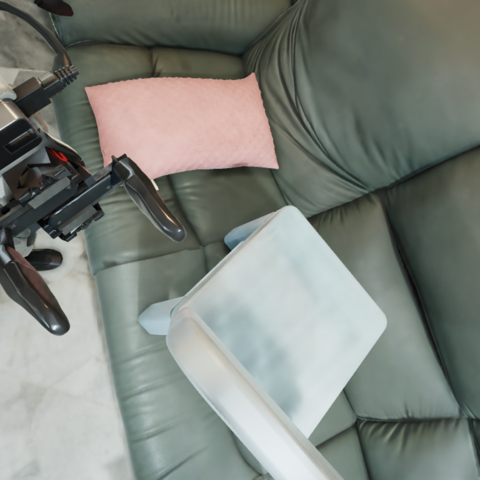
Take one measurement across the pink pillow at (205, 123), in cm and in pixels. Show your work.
Actual size ≈ 41.3 cm
Edges: (99, 142), (265, 113)
Apparent size = sqrt((265 - 99)^2 + (142 - 113)^2) = 169 px
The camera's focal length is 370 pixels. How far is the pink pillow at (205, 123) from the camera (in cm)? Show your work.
Depth = focal length * actual size / apparent size = 370 * 41.3 / 169 = 90.4 cm
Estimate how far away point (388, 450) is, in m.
0.903
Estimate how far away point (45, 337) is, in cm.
115.5
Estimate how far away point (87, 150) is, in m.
0.882
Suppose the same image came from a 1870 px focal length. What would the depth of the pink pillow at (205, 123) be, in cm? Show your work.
Depth = focal length * actual size / apparent size = 1870 * 41.3 / 169 = 457.0 cm
